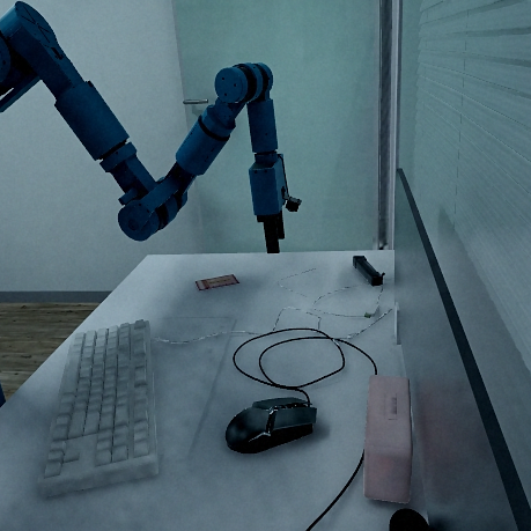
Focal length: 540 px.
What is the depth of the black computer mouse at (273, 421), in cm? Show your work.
Physical size ≈ 11.9 cm
Opposite edges: (225, 438), (314, 407)
Size in the image = √((314 - 225)² + (438 - 407)²) = 94 px
Depth = focal length · physical size / size in the image = 540 · 11.9 / 94 = 68.4 cm
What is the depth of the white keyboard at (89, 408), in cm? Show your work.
Physical size ≈ 14.1 cm
Opposite edges: (54, 410), (154, 405)
Size in the image = √((154 - 54)² + (410 - 405)²) = 100 px
Depth = focal length · physical size / size in the image = 540 · 14.1 / 100 = 76.1 cm
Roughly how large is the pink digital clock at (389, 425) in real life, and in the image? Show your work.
Physical size ≈ 14.1 cm
Opposite edges: (385, 500), (392, 376)
Size in the image = √((392 - 385)² + (500 - 376)²) = 124 px
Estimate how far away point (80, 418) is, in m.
0.697
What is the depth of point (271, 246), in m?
1.015
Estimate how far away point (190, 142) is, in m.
0.987
